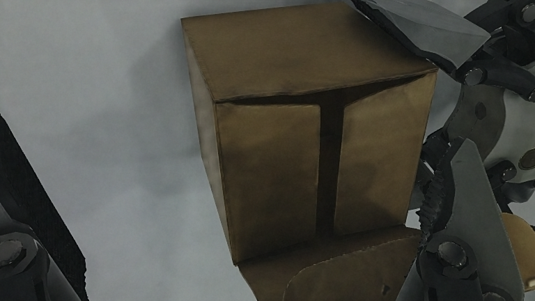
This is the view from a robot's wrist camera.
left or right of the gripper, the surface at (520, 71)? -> right
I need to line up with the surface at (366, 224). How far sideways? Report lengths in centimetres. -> 5 right
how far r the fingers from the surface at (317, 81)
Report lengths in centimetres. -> 4
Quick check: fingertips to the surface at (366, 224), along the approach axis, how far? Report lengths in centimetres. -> 2
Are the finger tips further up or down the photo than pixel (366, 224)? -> up
